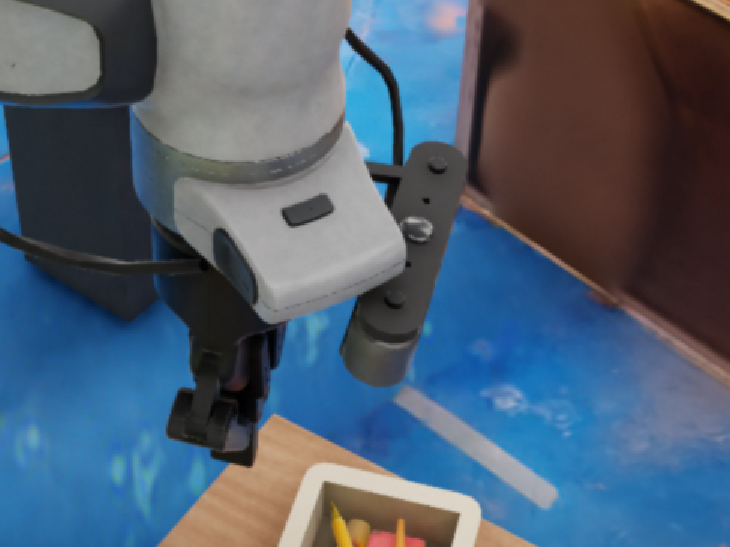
The camera depth at the spot at pixel x=658, y=41 is 1.31 metres.
The camera depth at the spot at pixel x=585, y=260 is 1.51 metres.
The camera depth at the spot at pixel x=287, y=334 is 1.46 metres.
The camera depth at the spot at pixel x=203, y=243 is 0.65 metres.
